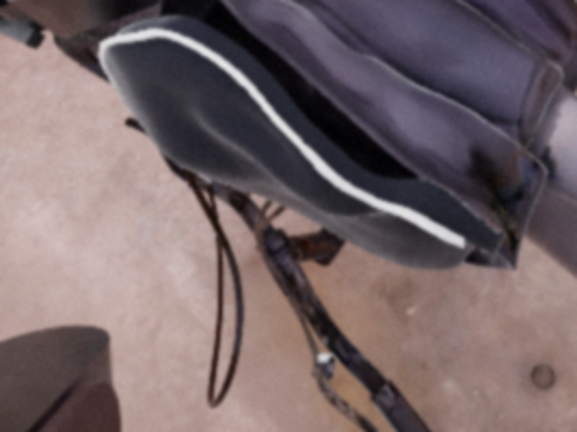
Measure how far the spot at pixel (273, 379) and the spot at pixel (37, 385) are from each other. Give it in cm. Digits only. 99
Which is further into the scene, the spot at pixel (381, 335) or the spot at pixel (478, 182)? spot at pixel (381, 335)
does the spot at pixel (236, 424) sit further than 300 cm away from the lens no
